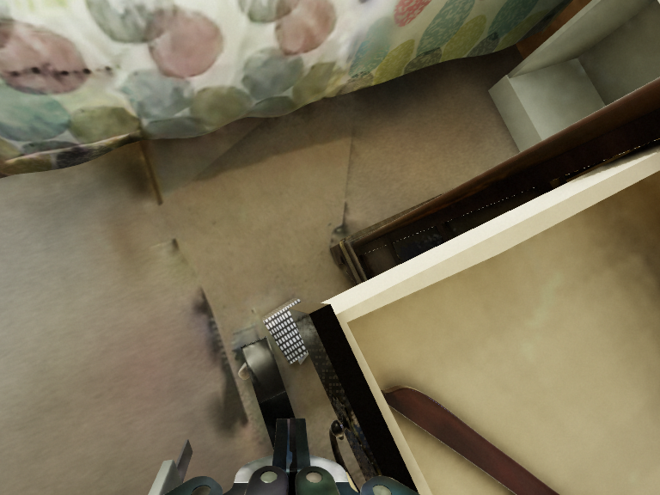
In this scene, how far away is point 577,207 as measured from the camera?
0.692 ft

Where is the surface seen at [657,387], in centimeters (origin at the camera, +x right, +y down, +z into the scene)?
(27.3, 11.9, 29.0)

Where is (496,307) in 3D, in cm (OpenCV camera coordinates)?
(13.4, 4.9, 26.3)

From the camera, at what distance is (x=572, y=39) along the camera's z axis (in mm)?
1053

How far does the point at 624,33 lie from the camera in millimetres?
1134

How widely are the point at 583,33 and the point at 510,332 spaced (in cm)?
126.9

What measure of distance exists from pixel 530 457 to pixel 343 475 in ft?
0.738

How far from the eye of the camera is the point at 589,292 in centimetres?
29.0

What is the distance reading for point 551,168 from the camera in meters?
0.312

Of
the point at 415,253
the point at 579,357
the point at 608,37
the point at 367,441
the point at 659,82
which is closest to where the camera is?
the point at 367,441

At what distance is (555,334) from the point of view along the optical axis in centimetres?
27.3

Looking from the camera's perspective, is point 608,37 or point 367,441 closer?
point 367,441

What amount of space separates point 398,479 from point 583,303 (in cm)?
24.1

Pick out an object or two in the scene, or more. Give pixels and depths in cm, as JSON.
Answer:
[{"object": "wooden hanger", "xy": [403, 397], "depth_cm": 21.4}]

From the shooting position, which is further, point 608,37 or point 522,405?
point 608,37

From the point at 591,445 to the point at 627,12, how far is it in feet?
4.524

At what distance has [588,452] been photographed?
261mm

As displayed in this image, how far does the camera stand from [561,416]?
261mm
